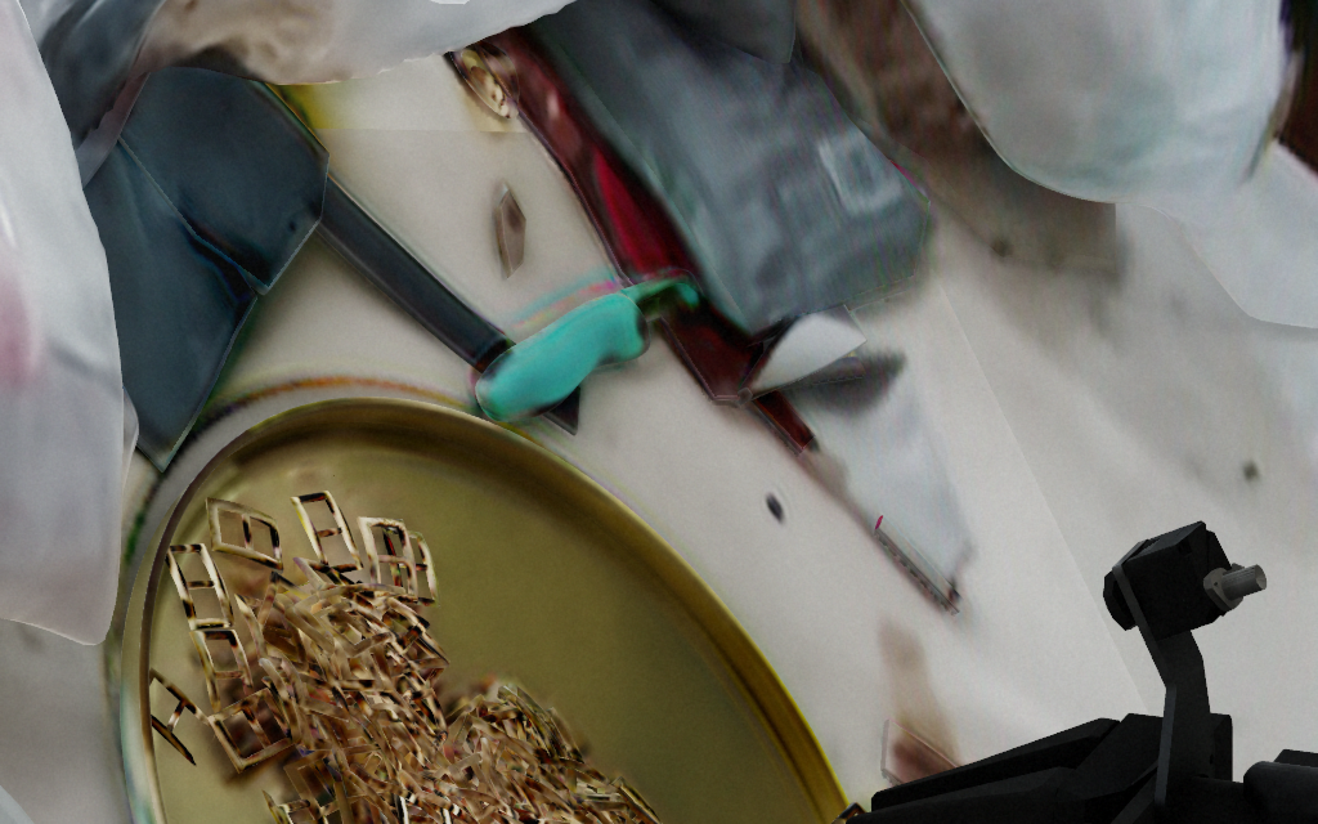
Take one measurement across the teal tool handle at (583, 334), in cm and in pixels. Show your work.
Physical size ~ 2.3 cm
Opposite edges: (569, 311), (601, 365)
Size in pixels = sqrt((601 - 569)**2 + (365 - 311)**2) = 63 px
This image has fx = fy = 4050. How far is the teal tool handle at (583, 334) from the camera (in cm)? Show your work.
Depth = focal length * physical size / size in pixels = 4050 * 2.3 / 63 = 147.9 cm
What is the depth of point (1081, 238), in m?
1.810
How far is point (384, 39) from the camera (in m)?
1.410
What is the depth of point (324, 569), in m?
1.308
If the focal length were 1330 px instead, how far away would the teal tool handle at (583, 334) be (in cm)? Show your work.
Depth = focal length * physical size / size in pixels = 1330 * 2.3 / 63 = 48.6 cm
